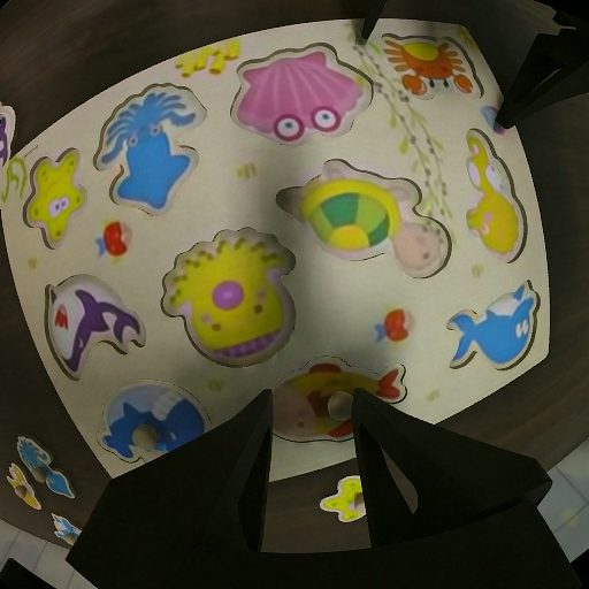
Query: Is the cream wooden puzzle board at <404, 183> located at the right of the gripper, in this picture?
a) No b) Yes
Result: b
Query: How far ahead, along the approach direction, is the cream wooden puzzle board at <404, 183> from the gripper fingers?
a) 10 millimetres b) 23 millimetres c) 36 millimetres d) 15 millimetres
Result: c
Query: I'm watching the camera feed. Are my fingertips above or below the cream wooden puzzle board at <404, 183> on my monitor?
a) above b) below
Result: b
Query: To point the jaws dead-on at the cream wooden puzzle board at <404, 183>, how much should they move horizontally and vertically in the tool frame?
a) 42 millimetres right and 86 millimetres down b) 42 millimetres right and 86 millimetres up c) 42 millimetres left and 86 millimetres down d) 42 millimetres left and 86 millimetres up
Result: b
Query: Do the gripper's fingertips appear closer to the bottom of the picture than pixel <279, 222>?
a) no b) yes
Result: b
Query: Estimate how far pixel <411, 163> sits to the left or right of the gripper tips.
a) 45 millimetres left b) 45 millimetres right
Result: b
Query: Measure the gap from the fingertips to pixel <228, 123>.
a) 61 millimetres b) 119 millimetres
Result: b
